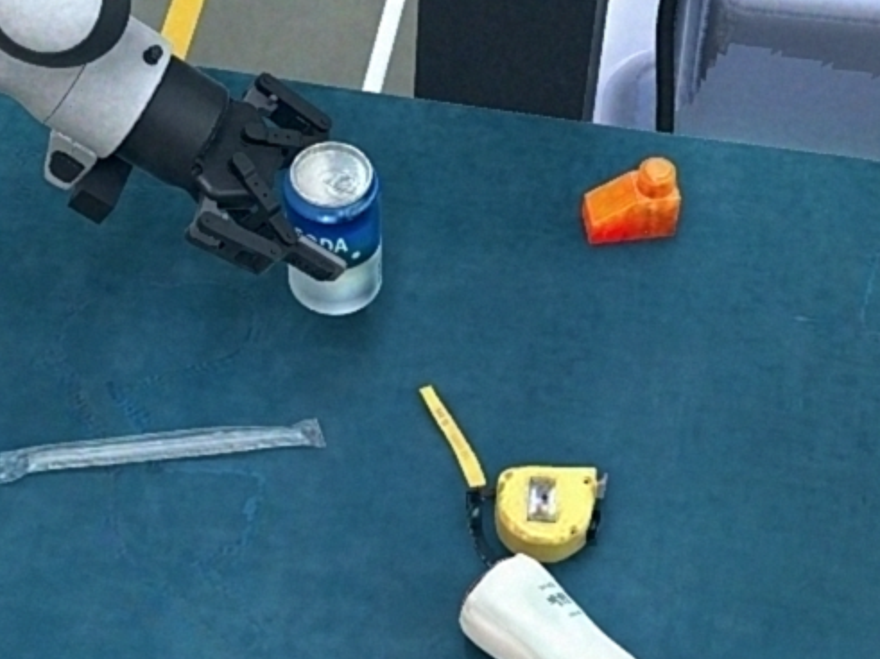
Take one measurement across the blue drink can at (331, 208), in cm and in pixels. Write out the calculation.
Actual span ≈ 12.2 cm
Edge pixels: (329, 141), (335, 315)
Apparent span = √((335 - 329)² + (315 - 141)²) = 174 px
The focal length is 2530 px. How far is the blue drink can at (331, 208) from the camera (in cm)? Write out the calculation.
Distance = focal length × actual span / apparent span = 2530 × 12.2 / 174 = 177.4 cm
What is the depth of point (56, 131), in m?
1.628
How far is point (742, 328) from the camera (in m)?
1.769
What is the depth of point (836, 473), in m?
1.696
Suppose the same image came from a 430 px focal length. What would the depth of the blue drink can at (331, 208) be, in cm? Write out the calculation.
Distance = focal length × actual span / apparent span = 430 × 12.2 / 174 = 30.1 cm
